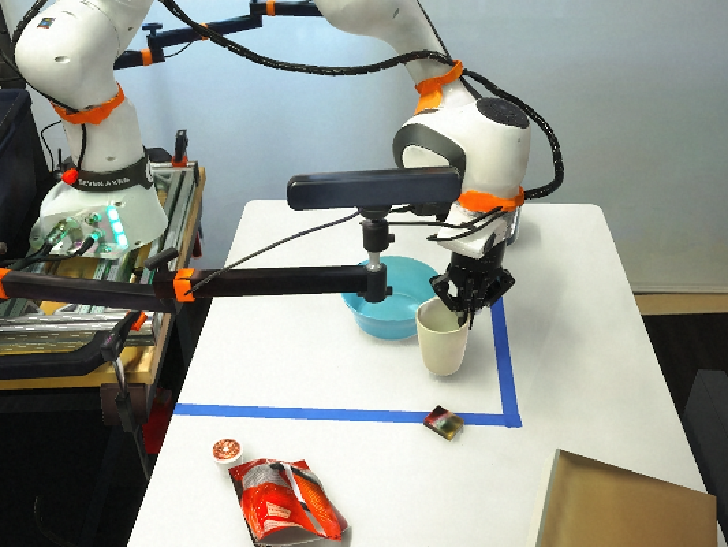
[request] depth check: the red snack bag located at 271,491 vs the beige mug located at 440,338, which is farther
Format: JSON
[reply] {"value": "beige mug"}
[request] What's the distance to the small white cup located at 224,447 from the camera position? Give it in centimetres. Roughly is fine. Format: JSON
[reply] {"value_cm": 102}
[request] is point 201,529 further away than 60 centimeters from cam
Format: JSON
[reply] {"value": true}
